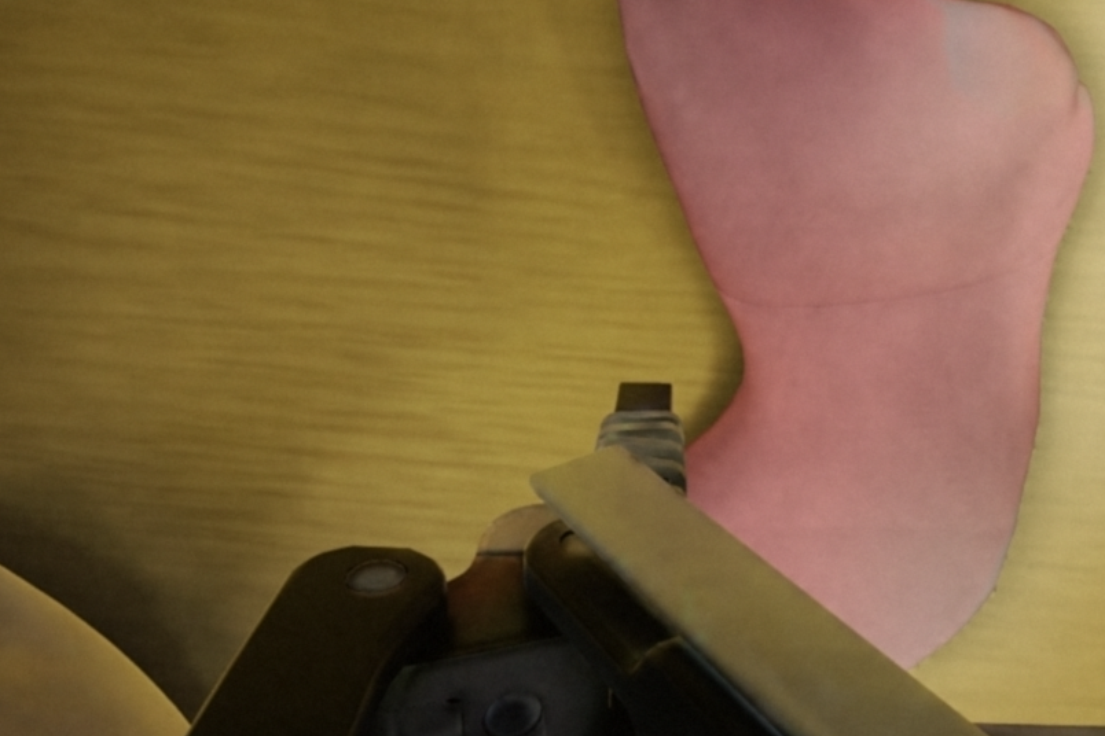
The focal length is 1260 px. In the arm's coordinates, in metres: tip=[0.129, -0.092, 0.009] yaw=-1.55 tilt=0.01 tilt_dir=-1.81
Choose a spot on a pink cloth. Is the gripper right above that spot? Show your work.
Pink cloth: pixel (858, 165)
Where the gripper would land: (878, 316)
Gap right in the picture ~ -0.006 m
Gap up in the picture ~ 0.029 m
Picture right, in the arm's axes = (cos(yaw), sin(yaw)) = (cos(-1.55), sin(-1.55)) = (0.021, -1.000)
Picture up, in the arm's axes = (-sin(yaw), cos(yaw)) = (1.000, 0.021)
Move = gap right * picture right + gap up * picture up = -0.006 * (0.021, -1.000) + 0.029 * (1.000, 0.021) = (0.029, 0.007) m
New position = tip + move = (0.129, -0.092) + (0.029, 0.007) = (0.158, -0.085) m
Length of the move = sqrt(0.029**2 + 0.007**2) = 0.030 m
Lined up (within 0.02 m)? 0.030 >= 0.02, so no
